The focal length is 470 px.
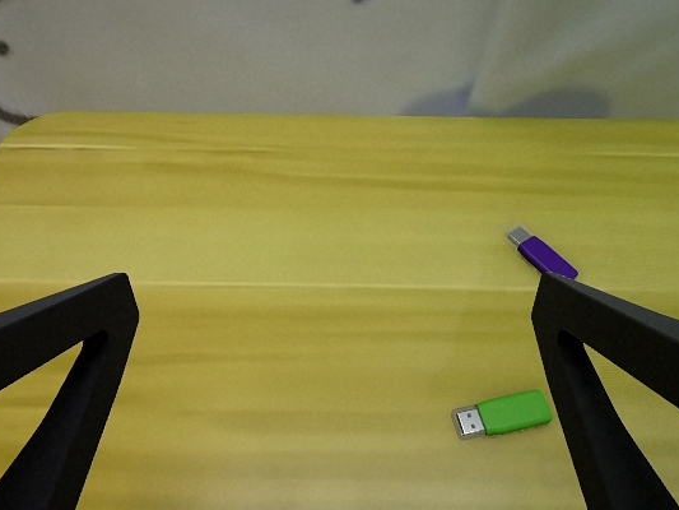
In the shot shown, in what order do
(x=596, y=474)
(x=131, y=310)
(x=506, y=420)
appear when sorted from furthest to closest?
(x=506, y=420) > (x=131, y=310) > (x=596, y=474)

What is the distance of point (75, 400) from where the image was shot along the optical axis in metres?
0.10

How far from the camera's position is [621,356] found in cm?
8.0

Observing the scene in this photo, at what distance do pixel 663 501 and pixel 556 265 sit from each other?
0.25 metres

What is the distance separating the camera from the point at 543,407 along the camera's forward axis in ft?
0.84

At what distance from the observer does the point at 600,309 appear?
0.282 feet

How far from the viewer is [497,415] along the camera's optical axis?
255 millimetres

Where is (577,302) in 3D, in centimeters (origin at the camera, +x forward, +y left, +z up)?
(9.4, -4.8, -1.0)

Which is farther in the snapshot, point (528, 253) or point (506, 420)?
point (528, 253)

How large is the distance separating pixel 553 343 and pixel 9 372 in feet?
0.34

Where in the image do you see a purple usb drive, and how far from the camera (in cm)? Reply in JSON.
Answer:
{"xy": [538, 254], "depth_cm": 31.8}

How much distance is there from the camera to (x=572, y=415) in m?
0.10

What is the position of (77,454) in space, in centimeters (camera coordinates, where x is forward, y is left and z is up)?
(9.5, 5.2, -4.0)

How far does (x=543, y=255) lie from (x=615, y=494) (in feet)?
0.83

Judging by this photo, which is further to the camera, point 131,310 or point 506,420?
point 506,420

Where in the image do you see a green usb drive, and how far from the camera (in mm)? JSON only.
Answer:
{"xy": [526, 411], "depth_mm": 256}

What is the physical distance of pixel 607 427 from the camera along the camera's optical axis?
0.304 ft

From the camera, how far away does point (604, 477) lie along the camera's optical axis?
8.7 centimetres

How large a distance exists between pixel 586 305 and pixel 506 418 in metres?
0.19
